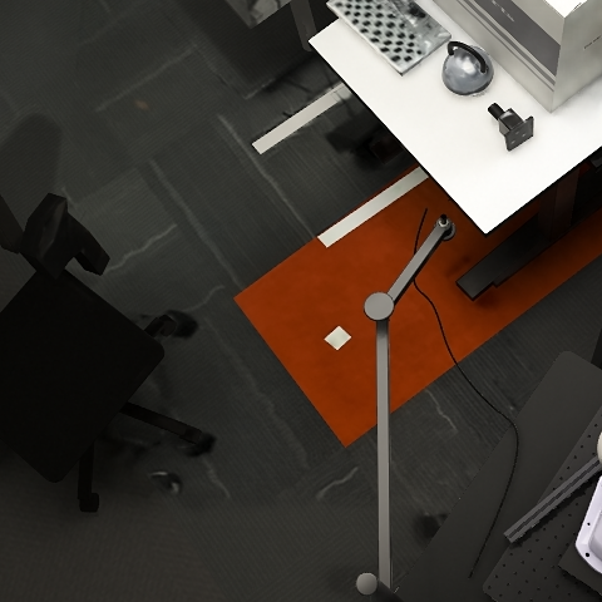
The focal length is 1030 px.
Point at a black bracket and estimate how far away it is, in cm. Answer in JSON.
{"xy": [523, 131], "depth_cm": 253.1}
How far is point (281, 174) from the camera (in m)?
3.408
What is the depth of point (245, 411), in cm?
315.3
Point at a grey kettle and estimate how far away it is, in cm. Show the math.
Pixel: (459, 67)
Edge pixels: (443, 65), (492, 75)
Apparent size = sqrt((492 - 443)^2 + (75 - 65)^2) = 50 px
Real size: about 12.8 cm
Distance = focal length * real size / apparent size = 1030 * 12.8 / 50 = 263.7 cm
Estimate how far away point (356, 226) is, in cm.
329.5
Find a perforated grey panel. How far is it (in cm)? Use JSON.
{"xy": [384, 29], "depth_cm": 273.9}
